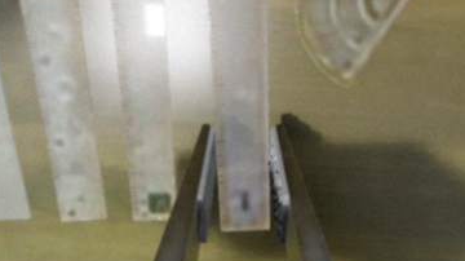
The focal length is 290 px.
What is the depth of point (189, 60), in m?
0.165
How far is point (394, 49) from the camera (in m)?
0.165
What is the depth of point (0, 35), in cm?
16.1
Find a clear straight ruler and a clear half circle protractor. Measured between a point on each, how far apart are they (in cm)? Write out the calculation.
Clear straight ruler: pixel (141, 25), depth ≈ 15.8 cm
Clear half circle protractor: pixel (331, 17), depth ≈ 15.7 cm
Offset across the image ≈ 10.4 cm
Depth offset = 15.8 − 15.7 = 0.1 cm
Straight-line distance = √(offset across the image² + depth offset²) = √(10.4² + 0.1²) = 10.4 cm
